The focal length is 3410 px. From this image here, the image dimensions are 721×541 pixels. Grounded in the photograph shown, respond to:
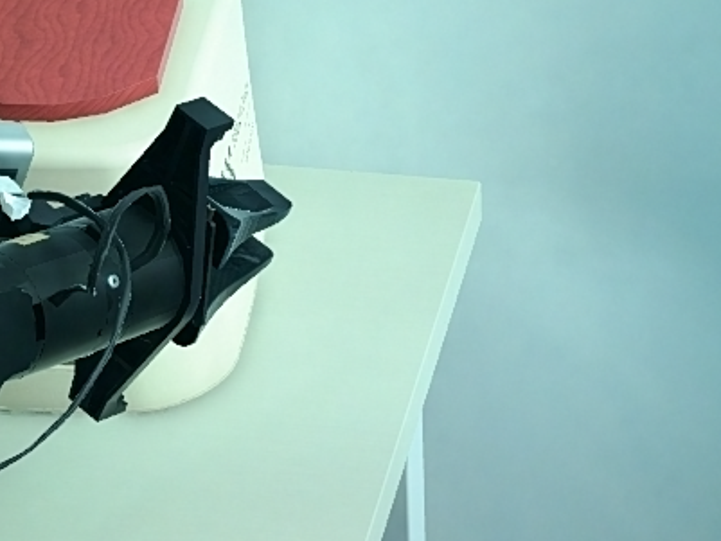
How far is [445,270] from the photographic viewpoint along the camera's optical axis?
5.899ft

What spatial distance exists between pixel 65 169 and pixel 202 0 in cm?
16.0

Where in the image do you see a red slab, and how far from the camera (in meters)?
(62, 62), 1.680 meters

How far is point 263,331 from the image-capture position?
1.75 m

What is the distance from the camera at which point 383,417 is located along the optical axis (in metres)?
1.69

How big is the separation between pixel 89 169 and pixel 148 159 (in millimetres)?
141

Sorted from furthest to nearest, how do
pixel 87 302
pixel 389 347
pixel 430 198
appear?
pixel 430 198
pixel 389 347
pixel 87 302

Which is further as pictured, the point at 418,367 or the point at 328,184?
the point at 328,184

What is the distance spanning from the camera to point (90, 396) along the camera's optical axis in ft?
5.07

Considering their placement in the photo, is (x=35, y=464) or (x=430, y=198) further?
(x=430, y=198)

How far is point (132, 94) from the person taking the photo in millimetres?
1662

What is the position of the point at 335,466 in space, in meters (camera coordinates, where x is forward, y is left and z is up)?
(1.657, 0.012, -0.095)

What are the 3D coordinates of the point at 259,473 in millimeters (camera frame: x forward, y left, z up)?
(1654, 49, -98)

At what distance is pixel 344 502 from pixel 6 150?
0.26m

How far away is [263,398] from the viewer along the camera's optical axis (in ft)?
5.60

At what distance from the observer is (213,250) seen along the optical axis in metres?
1.51

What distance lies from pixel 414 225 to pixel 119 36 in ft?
0.73

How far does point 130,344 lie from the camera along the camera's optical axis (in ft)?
5.02
